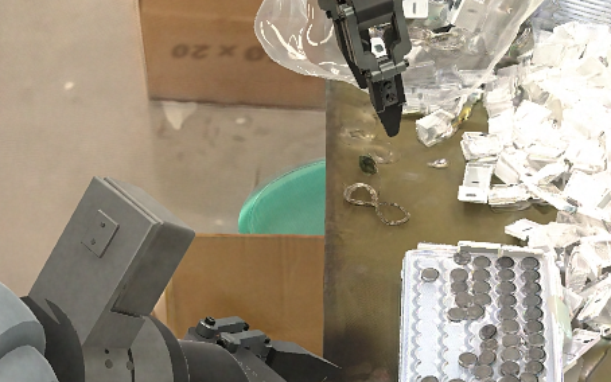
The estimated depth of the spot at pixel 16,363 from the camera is 60.8 centimetres.
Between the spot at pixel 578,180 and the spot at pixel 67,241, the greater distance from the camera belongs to the spot at pixel 578,180.
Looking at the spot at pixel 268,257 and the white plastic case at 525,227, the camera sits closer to the white plastic case at 525,227.
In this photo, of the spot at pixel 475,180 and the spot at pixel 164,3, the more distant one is the spot at pixel 164,3.
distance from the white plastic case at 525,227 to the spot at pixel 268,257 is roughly 66.8 centimetres
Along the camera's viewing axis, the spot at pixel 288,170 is 207.7 centimetres out.
